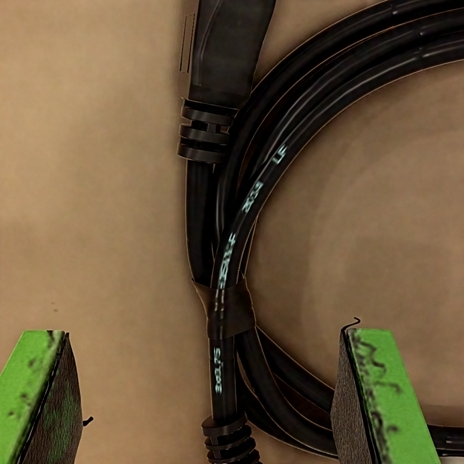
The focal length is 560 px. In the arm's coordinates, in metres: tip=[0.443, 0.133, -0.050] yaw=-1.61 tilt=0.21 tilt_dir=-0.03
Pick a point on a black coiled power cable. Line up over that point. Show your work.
Black coiled power cable: pixel (227, 69)
Going straight down, the gripper lands at: (216, 294)
Gap right in the picture ≈ 0.003 m
Gap up in the picture ≈ 0.053 m
Picture right, in the arm's axes = (cos(yaw), sin(yaw)) = (cos(-1.61), sin(-1.61)) = (-0.039, -0.999)
Picture up, in the arm's axes = (-sin(yaw), cos(yaw)) = (0.999, -0.039)
Move = gap right × picture right + gap up × picture up = 0.003 × (-0.039, -0.999) + 0.053 × (0.999, -0.039) = (0.053, -0.005) m
New position = tip + move = (0.443, 0.133) + (0.053, -0.005) = (0.496, 0.128) m
Length of the move = √(0.053² + (-0.005)²) = 0.053 m
Lined up already (within 0.02 m)? 0.053 ≥ 0.02, so no
